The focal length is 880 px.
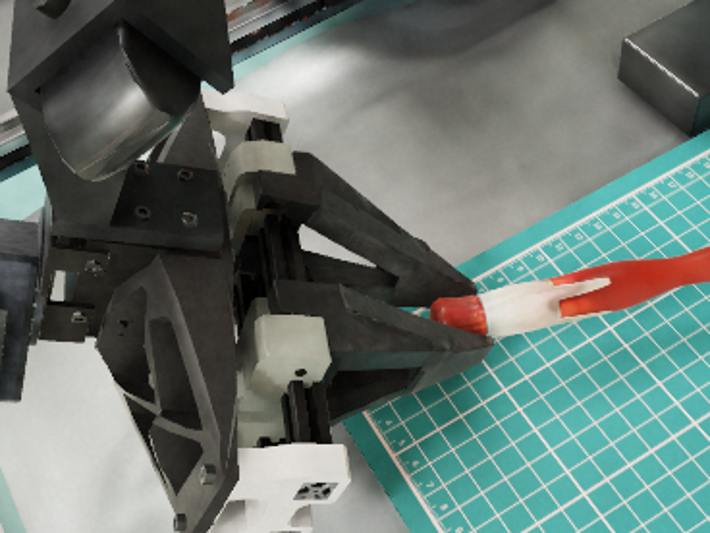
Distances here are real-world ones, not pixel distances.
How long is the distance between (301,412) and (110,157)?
0.096 m

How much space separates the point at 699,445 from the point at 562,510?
5.6 centimetres

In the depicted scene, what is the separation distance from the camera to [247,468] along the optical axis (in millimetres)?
222

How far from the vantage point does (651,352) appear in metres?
0.329

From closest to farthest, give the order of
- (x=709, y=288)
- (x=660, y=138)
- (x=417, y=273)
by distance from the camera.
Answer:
(x=417, y=273) < (x=709, y=288) < (x=660, y=138)

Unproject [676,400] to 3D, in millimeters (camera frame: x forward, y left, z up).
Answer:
(316, -119, -50)

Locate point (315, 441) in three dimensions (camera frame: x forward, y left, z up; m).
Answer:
(0.238, 0.011, -0.048)

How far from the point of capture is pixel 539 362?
334 mm

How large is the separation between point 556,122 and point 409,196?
80 mm

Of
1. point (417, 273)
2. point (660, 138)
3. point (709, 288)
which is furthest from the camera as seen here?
point (660, 138)

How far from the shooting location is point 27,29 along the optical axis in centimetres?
18.3

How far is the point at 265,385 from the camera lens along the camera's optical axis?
246 mm

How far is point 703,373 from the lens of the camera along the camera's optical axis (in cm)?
32.1

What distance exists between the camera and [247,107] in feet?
1.018

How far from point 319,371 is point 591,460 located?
121 mm

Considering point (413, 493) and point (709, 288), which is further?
point (709, 288)

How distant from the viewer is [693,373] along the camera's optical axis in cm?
32.1

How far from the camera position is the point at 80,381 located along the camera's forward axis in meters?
0.365

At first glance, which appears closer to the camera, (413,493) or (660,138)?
(413,493)

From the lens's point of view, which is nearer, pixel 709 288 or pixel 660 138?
pixel 709 288

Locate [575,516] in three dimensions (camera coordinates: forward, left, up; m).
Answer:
(0.296, -0.077, -0.087)

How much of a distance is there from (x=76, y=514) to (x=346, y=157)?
19.6cm
